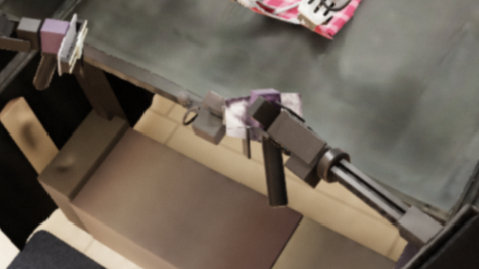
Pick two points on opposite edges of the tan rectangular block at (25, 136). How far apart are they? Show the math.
Actual span ≈ 7.9 cm
Edge pixels: (16, 143), (41, 125)
Apparent span = √((41 - 16)² + (143 - 125)²) = 31 px
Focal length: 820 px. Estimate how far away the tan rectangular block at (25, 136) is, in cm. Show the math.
Distance = focal length × actual span / apparent span = 820 × 7.9 / 31 = 209.0 cm
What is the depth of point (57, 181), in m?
2.065
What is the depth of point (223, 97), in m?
1.465
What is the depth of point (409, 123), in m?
1.344
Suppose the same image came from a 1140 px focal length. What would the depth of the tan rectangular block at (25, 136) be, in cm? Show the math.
Distance = focal length × actual span / apparent span = 1140 × 7.9 / 31 = 290.5 cm
